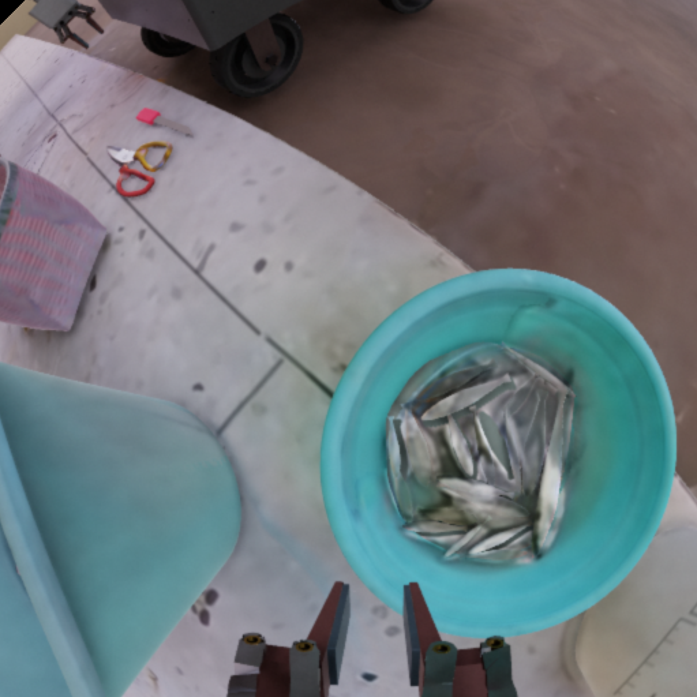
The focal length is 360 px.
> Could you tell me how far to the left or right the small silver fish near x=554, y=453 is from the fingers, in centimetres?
Right 16.9 centimetres
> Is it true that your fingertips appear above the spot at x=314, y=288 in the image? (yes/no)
No
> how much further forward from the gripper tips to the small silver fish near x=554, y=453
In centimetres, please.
15.3 centimetres
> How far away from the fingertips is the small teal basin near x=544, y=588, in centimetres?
20.9 centimetres
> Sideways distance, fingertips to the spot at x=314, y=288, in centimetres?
Left 7.2 centimetres
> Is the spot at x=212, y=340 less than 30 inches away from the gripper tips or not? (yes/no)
Yes
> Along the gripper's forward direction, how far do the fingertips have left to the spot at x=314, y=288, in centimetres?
19.7 centimetres
